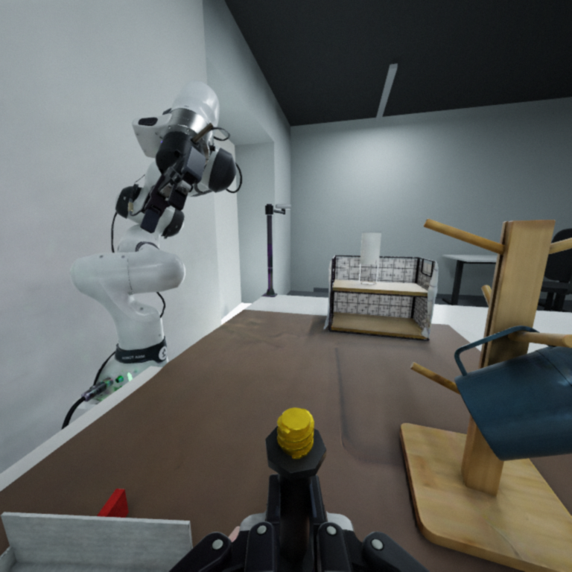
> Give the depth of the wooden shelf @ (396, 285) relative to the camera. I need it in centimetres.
84.1 cm
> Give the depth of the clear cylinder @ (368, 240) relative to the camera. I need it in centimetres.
81.4 cm
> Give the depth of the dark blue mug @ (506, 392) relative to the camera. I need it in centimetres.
21.4 cm
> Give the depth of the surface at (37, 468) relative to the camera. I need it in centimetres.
34.4 cm
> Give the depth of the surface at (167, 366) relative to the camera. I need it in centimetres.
59.2 cm
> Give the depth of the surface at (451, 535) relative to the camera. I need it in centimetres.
25.6 cm
